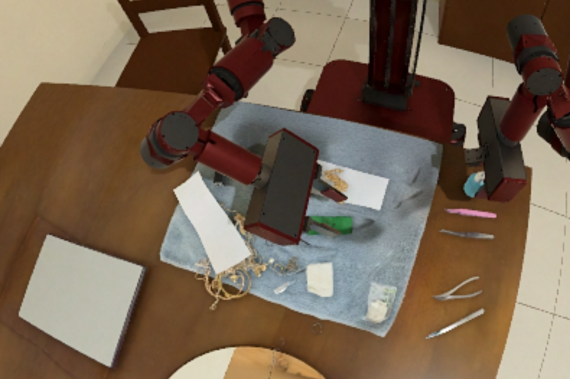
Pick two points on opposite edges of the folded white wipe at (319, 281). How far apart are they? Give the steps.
Actual size ≈ 5.7 cm
Edge pixels: (319, 263), (319, 295)
Size in the image = 295 - 263 = 32 px
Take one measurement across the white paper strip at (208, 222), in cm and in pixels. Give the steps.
Actual size ≈ 6.8 cm
Edge pixels: (196, 230), (225, 212)
Size in the image = √((225 - 196)² + (230 - 212)²) = 34 px
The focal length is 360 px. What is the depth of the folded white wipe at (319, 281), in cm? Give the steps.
Distance from the camera = focal length · actual size / size in the image = 360 · 5.7 / 32 = 64.1 cm
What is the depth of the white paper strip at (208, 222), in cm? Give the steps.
Distance from the camera = focal length · actual size / size in the image = 360 · 6.8 / 34 = 72.0 cm
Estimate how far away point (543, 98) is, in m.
0.349
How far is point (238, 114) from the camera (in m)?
0.834
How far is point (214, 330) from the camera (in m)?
0.650
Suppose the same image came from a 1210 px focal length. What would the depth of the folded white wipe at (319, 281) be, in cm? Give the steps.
Distance from the camera = focal length · actual size / size in the image = 1210 · 5.7 / 32 = 215.5 cm
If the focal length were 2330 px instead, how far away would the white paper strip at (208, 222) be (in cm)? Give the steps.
Distance from the camera = focal length · actual size / size in the image = 2330 · 6.8 / 34 = 466.0 cm
